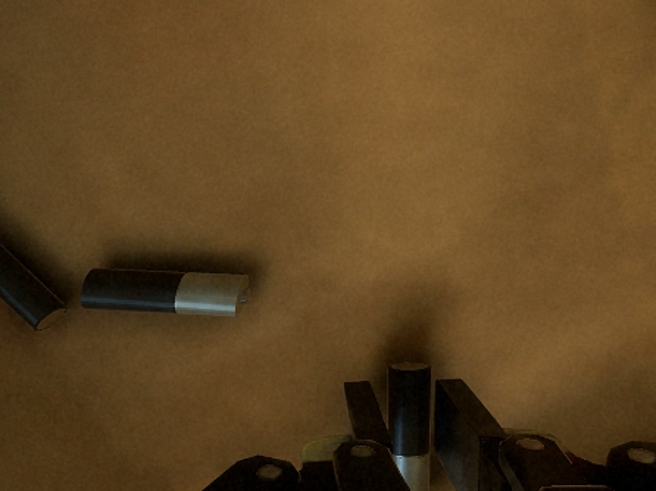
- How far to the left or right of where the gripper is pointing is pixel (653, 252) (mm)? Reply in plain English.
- Measured sideways from the fingers, the position of pixel (653, 252) is 67mm right.
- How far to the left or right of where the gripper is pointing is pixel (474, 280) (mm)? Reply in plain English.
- Measured sideways from the fingers, the position of pixel (474, 280) is 20mm right.
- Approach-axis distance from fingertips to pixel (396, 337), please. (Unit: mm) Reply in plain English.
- Only counting the approach direction, pixel (396, 337) is forward of the fingertip plane by 12mm.
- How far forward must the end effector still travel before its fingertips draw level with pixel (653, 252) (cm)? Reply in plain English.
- The along-axis distance from the fingertips to pixel (653, 252) works out to 1.1cm.
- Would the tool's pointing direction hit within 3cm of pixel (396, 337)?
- yes
